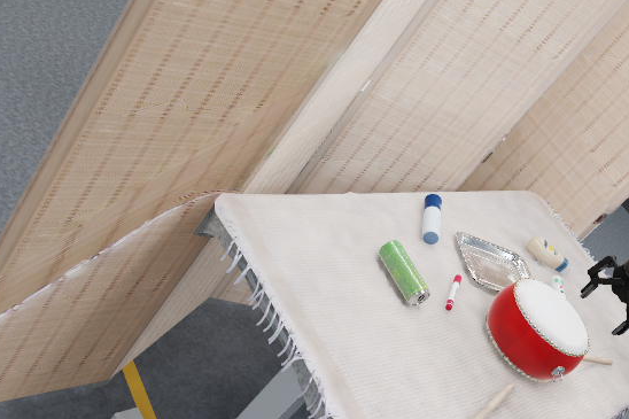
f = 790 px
[request] Does a 30cm opening suffice to grasp the red drum located at (546,338) across its width? Answer yes or no.
[reply] Yes.
[request] Report the depth value at the red drum located at (546,338). No need to be exact.
[reply] About 174cm.
[request] closer one? the silver metal tray / the green can located at (401,265)
[reply] The green can.
[request] How far is the red drum located at (546,338) located from the green can located at (401,265)? No need to be exact.
[reply] About 36cm.
